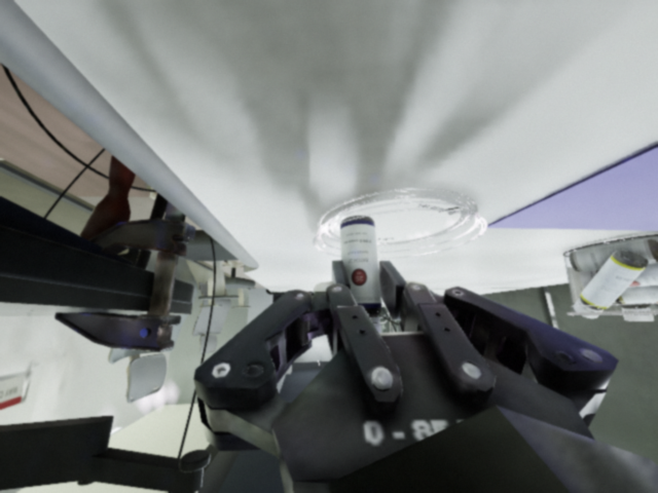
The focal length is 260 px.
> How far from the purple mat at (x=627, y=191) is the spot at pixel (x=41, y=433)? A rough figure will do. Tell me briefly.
It comes to 62 cm.
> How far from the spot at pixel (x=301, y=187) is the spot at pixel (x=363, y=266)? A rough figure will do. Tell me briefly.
It comes to 6 cm.
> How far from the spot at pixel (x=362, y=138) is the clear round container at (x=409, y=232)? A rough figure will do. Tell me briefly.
It comes to 13 cm.
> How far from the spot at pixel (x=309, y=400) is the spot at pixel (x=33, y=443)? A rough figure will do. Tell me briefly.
It comes to 47 cm.
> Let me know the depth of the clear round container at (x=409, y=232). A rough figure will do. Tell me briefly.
Looks like 21 cm.
